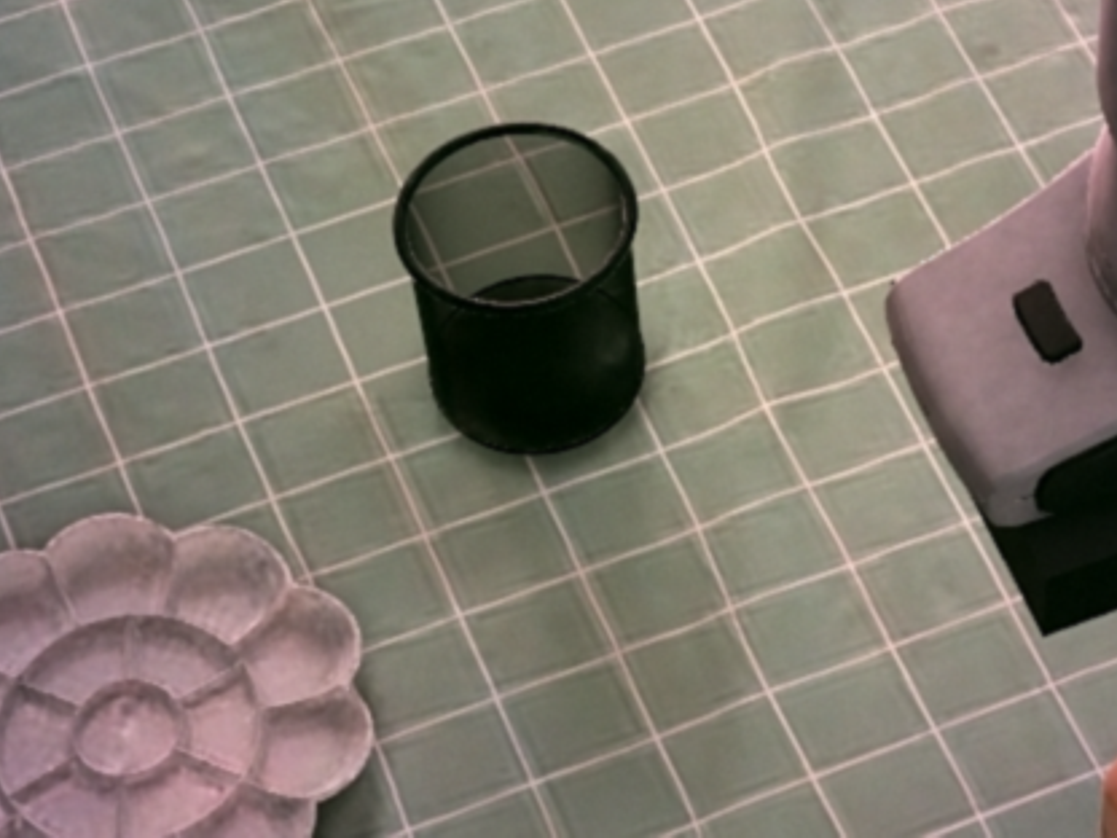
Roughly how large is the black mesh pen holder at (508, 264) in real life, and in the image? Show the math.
Actual size ~ 12.8 cm
Opposite edges: (491, 123), (572, 448)
Size in the image = sqrt((572 - 491)**2 + (448 - 123)**2) = 335 px
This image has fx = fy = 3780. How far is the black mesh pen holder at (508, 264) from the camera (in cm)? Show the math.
Distance = focal length * actual size / size in the image = 3780 * 12.8 / 335 = 144.4 cm
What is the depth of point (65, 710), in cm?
138.1
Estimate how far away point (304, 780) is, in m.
1.364
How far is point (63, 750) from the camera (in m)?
1.373
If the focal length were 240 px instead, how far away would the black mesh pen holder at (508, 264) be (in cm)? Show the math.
Distance = focal length * actual size / size in the image = 240 * 12.8 / 335 = 9.2 cm
